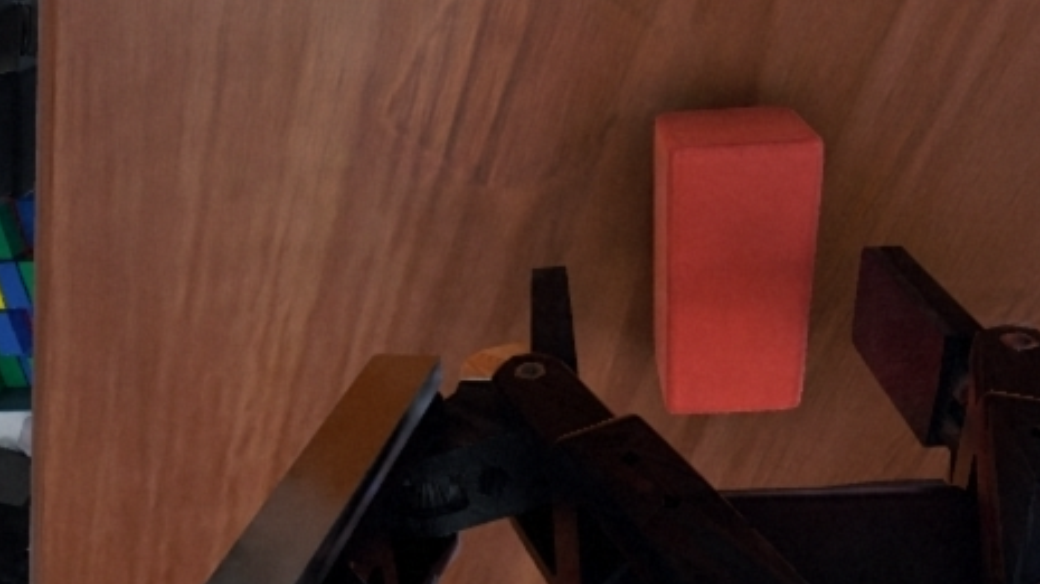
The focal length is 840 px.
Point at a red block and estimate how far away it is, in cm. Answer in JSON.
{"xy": [707, 222], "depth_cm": 16.3}
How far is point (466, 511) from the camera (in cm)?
12.3
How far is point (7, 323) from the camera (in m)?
1.01
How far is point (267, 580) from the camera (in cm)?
8.4
